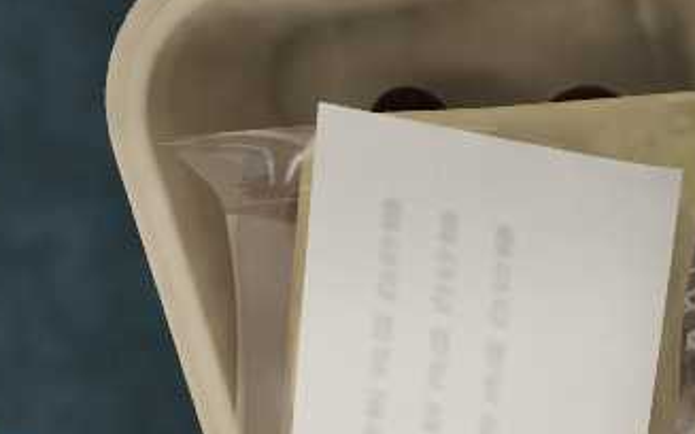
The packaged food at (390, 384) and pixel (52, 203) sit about 0.128 m from each other.
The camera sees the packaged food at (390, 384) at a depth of 0.211 m.
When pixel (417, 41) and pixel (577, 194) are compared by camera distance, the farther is pixel (417, 41).
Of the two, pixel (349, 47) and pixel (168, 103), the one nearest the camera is pixel (168, 103).
